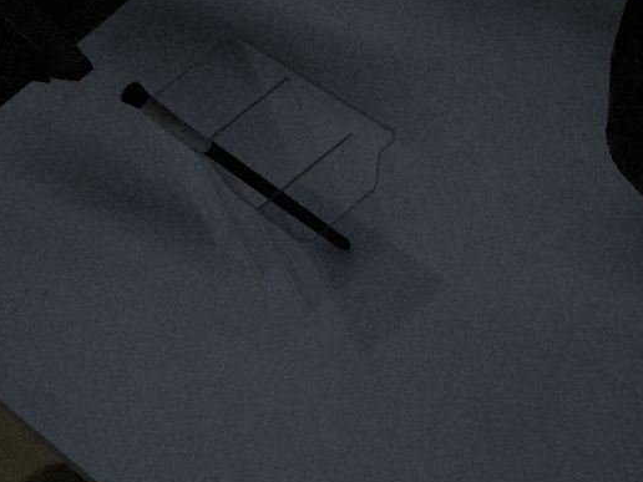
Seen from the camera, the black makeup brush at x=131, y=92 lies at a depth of 0.71 metres.
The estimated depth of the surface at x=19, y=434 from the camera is 0.82 metres.
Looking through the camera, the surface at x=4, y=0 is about 0.74 metres away.
